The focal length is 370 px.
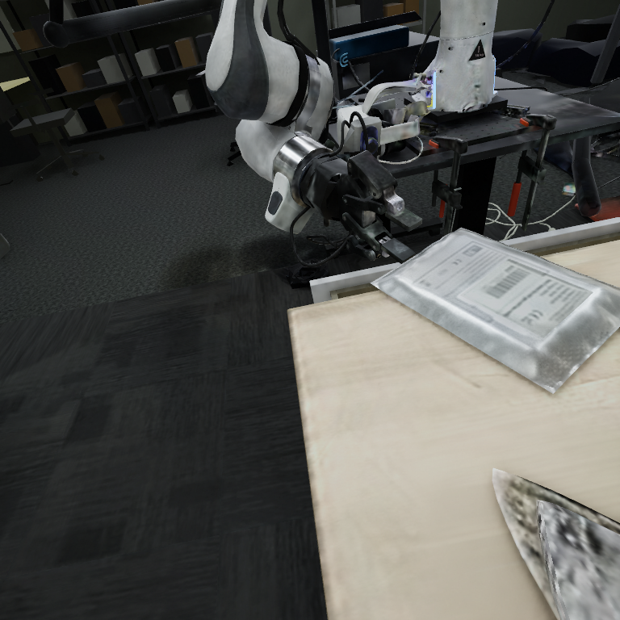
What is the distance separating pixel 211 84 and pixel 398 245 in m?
0.304

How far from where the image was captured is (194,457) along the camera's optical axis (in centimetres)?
122.4

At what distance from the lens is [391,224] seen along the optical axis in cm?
210.7

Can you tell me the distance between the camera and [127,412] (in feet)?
4.600

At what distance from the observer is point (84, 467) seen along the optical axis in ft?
4.125

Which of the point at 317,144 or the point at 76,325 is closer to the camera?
the point at 317,144

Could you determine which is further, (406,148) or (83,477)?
(83,477)

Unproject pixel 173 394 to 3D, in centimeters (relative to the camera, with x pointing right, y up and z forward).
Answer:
(-52.3, -32.4, 143.2)

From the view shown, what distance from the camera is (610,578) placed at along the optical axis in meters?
0.163

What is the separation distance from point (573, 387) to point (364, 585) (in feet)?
0.654

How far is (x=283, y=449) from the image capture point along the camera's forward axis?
1199 millimetres

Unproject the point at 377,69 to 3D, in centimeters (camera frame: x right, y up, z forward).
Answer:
(21.4, 76.6, 118.4)

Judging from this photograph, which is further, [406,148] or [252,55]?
[406,148]

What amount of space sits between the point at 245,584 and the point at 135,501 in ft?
1.433

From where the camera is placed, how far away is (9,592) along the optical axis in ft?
3.308

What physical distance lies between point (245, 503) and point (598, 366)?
3.434 ft

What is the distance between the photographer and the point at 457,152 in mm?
757
